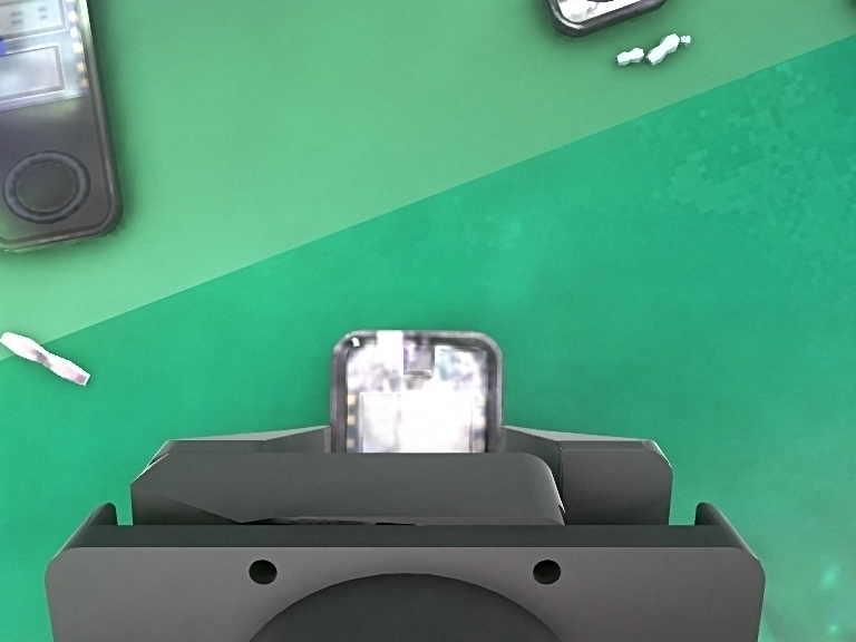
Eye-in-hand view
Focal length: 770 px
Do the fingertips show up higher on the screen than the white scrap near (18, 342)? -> no
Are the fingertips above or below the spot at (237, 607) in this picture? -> above
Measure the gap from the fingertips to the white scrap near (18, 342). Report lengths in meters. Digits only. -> 0.144
